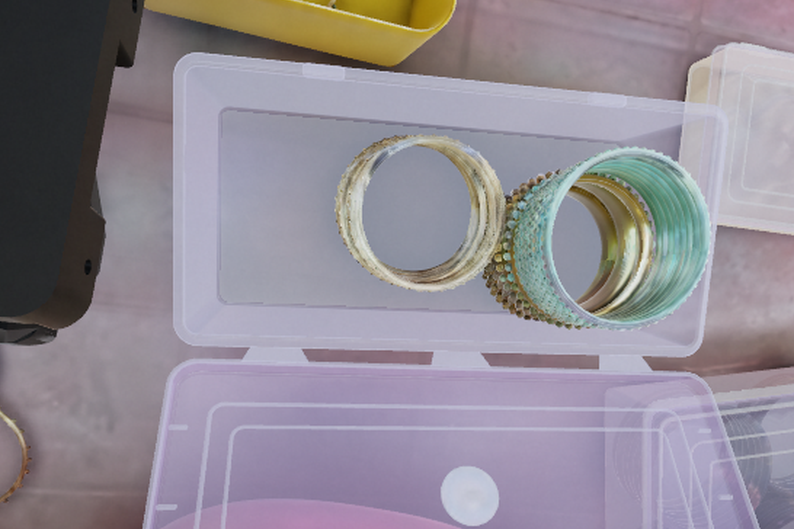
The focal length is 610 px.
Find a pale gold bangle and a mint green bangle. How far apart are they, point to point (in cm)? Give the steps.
Pale gold bangle: at (476, 180), depth ≈ 26.6 cm
Mint green bangle: at (649, 320), depth ≈ 23.5 cm
Offset across the image ≈ 8.8 cm
Depth offset = 26.6 - 23.5 = 3.1 cm
Total distance = √(offset across the image² + depth offset²) = √(8.8² + 3.1²) = 9.3 cm
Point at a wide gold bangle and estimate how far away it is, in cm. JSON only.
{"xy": [626, 246], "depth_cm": 28.1}
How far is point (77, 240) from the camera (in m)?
0.09
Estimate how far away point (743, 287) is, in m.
0.33
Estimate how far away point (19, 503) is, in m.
0.28
